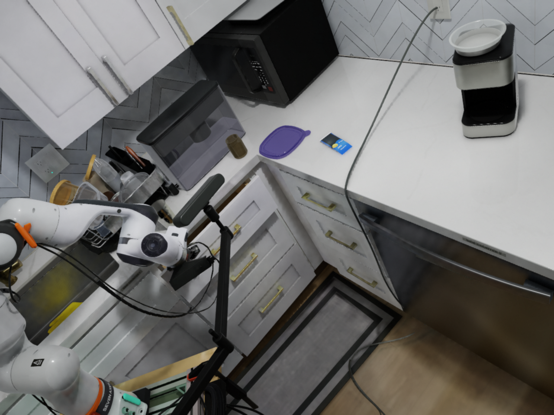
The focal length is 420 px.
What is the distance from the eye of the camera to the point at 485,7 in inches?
49.44

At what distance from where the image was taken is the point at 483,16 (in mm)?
1281

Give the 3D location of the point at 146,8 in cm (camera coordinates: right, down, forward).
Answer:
(-45.9, -70.0, 148.1)

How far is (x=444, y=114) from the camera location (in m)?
1.344

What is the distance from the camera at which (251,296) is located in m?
1.879

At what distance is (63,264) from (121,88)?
2.606 ft

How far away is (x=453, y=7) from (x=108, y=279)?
4.797ft

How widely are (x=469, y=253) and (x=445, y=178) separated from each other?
216mm

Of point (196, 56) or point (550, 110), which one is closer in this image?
point (550, 110)

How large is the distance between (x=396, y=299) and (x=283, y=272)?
522 mm

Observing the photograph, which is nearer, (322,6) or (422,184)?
(422,184)

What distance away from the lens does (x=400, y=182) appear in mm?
1231

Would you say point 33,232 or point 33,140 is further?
point 33,140

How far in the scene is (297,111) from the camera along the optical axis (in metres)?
1.705

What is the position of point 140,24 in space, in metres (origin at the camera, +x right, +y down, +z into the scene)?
(-0.486, -0.649, 1.492)

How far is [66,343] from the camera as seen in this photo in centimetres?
137.6

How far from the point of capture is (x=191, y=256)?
4.812 feet
